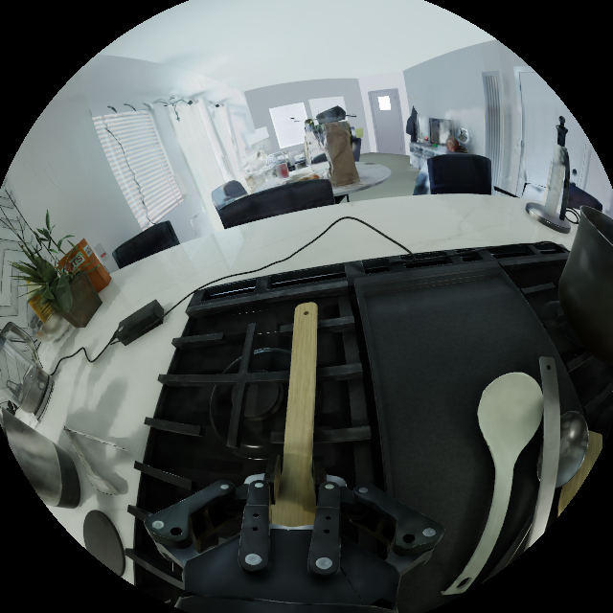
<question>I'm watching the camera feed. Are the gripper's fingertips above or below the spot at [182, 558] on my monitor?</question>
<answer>Above</answer>
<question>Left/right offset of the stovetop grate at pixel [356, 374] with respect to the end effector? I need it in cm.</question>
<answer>Right by 5.4 cm</answer>
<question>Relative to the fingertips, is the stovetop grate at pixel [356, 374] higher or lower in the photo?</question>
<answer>Higher</answer>
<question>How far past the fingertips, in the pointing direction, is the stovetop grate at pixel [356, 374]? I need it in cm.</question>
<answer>5.4 cm</answer>
